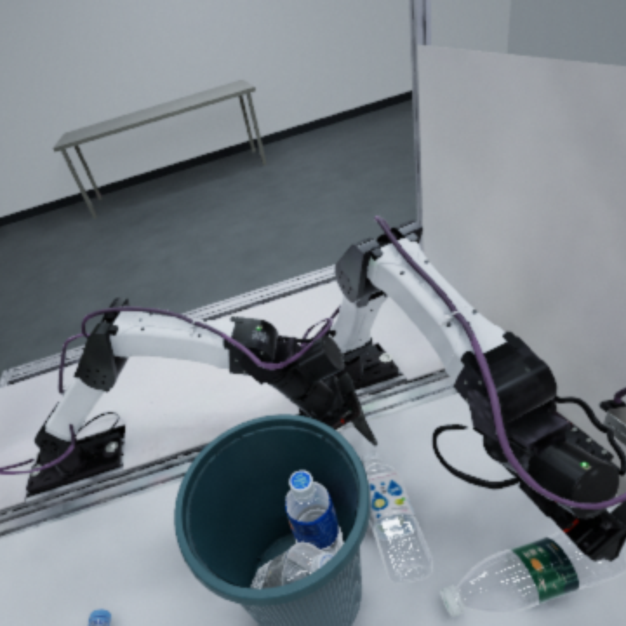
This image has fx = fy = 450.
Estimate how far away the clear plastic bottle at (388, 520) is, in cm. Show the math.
Actual size ≈ 6.3 cm
Endpoints: (372, 526), (413, 513)
Size in the image = √((413 - 372)² + (526 - 513)²) = 43 px
Depth = focal length · actual size / size in the image = 450 · 6.3 / 43 = 65.9 cm
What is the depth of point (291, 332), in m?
1.150
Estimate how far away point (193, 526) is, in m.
0.540
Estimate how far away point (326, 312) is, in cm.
118.7
